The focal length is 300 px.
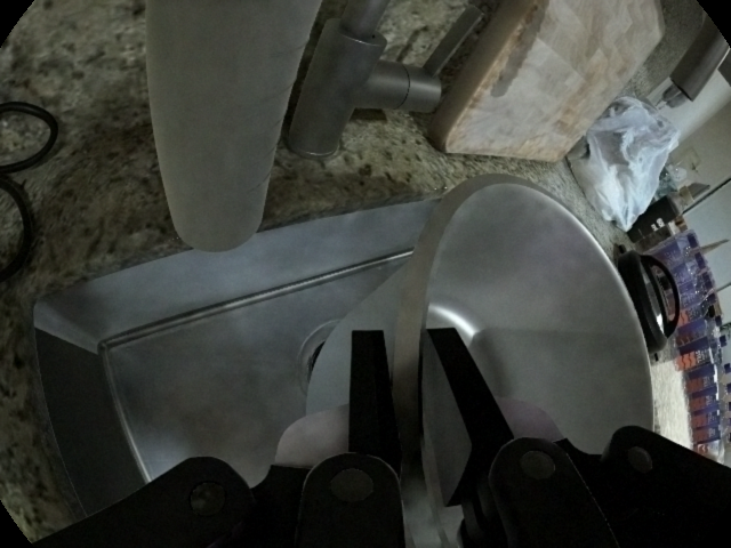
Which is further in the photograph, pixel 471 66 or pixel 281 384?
pixel 281 384

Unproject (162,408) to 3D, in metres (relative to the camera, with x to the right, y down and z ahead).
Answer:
(-0.206, 0.137, 0.231)

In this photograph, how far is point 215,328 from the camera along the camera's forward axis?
289 millimetres

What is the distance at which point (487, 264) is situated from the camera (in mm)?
184

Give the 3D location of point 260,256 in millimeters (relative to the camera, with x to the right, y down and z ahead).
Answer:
(-89, -15, 241)

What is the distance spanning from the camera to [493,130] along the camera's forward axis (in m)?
0.299

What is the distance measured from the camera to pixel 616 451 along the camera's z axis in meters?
0.026

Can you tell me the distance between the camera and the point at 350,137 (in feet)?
0.849

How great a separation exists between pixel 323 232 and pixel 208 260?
0.103 metres

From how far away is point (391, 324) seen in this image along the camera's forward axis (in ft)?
0.283

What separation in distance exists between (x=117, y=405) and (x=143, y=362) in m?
0.058

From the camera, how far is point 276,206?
198 millimetres

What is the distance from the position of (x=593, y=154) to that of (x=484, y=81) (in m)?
0.437

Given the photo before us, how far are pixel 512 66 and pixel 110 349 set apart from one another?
0.499 m

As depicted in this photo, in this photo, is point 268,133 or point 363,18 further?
point 363,18

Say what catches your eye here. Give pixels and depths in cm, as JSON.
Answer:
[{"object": "faucet", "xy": [340, 66], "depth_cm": 15.7}, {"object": "water bottle", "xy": [671, 204], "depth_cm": 44.9}, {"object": "light wooden cutting board", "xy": [575, 56], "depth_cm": 21.5}, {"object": "white bottle", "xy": [216, 162], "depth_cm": 10.1}]

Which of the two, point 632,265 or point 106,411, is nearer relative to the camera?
point 106,411

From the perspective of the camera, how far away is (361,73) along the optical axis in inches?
6.50
